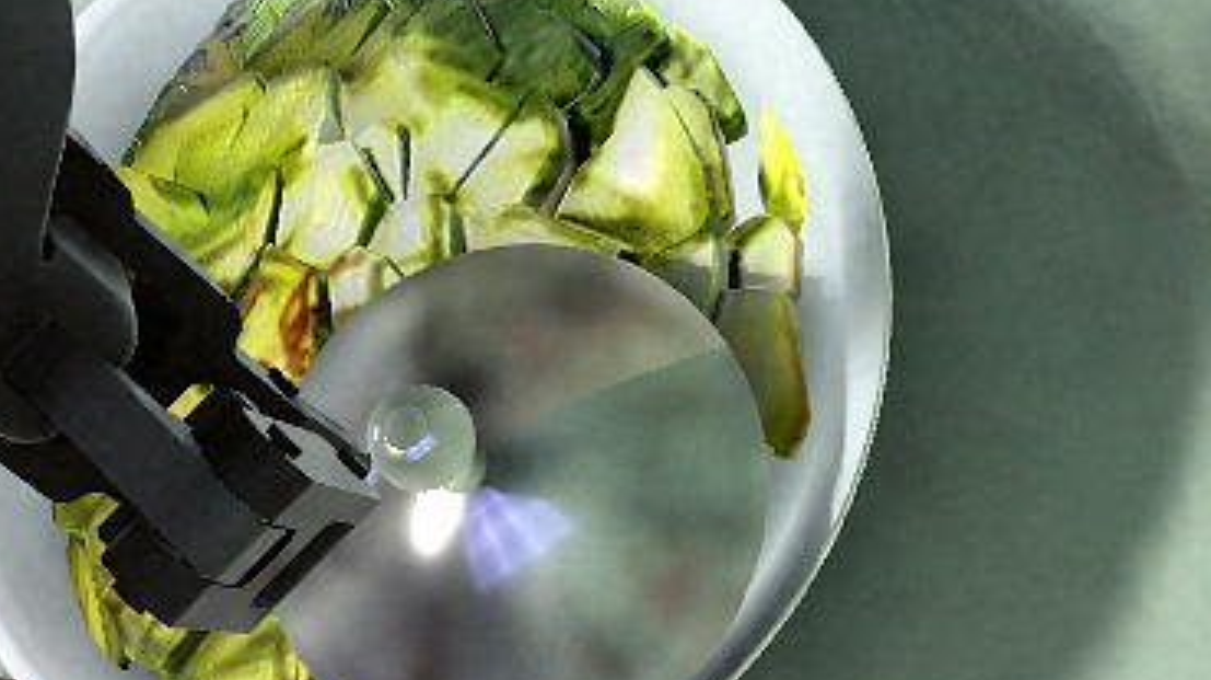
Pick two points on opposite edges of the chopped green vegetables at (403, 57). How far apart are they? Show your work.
Real size ~ 2.7 cm
Edges: (341, 84), (485, 23)
Size in the image = sqrt((485 - 341)**2 + (84 - 23)**2) = 156 px
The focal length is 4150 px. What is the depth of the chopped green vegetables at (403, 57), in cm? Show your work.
Distance from the camera = focal length * real size / size in the image = 4150 * 2.7 / 156 = 71.8 cm
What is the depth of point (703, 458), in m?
0.66
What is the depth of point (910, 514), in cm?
73.2
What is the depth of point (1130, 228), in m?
0.73
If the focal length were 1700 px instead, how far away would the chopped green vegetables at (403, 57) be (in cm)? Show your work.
Distance from the camera = focal length * real size / size in the image = 1700 * 2.7 / 156 = 29.4 cm
